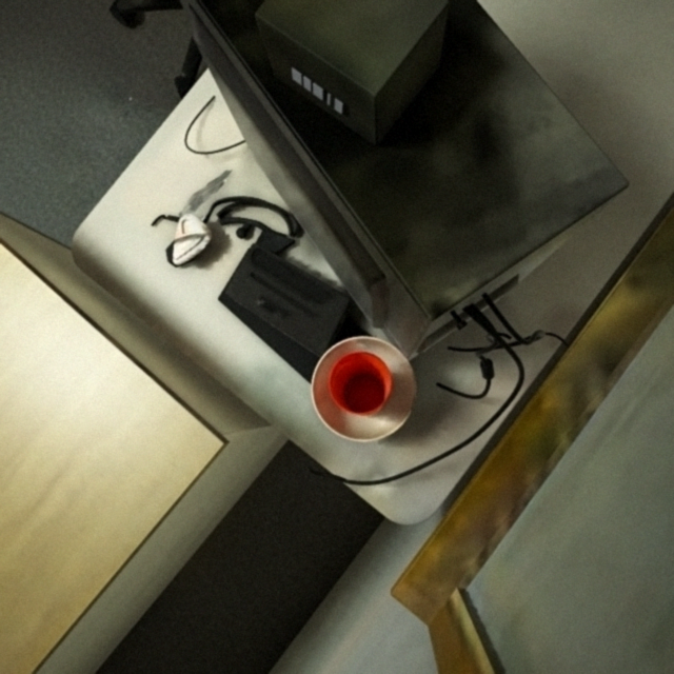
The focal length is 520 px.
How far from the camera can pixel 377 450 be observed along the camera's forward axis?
81.3cm

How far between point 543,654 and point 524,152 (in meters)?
0.378

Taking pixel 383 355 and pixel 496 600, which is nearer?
pixel 496 600

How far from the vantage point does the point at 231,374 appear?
0.847m

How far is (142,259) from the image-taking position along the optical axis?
88.5 centimetres

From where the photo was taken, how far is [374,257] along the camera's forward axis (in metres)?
0.460

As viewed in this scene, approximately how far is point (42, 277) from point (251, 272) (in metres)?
0.287

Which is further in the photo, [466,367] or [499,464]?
[466,367]

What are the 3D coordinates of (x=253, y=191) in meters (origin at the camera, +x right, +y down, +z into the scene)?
(-0.142, -0.247, 0.884)

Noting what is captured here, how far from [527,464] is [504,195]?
31.9 cm

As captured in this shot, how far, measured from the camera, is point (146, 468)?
65.9 centimetres

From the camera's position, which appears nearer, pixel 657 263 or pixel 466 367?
pixel 657 263

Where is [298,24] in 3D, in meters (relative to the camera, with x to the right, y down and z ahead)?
(-0.027, -0.223, 0.373)

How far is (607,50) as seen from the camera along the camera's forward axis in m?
0.864

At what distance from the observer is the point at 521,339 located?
510 mm

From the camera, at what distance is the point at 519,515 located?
582 mm

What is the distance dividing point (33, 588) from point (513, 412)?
31.62 inches
